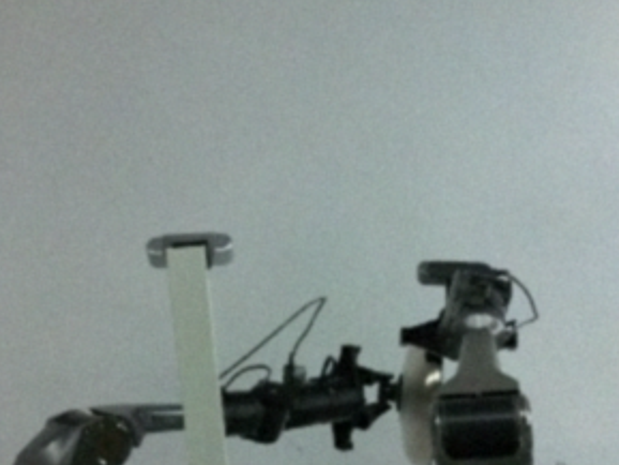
Q1. If I'm looking through this camera, how far away is the surface at x=258, y=406?
A1. About 1.71 metres.

Q2. Which one is closer to the lens, the surface at x=97, y=129 or the surface at x=210, y=451, in this image?
A2. The surface at x=210, y=451.

Q3. Give me the depth of the surface at x=386, y=358.
A3. About 2.13 metres.

Q4. the camera and the surface at x=110, y=191 more than 3 metres apart?
A4. No.

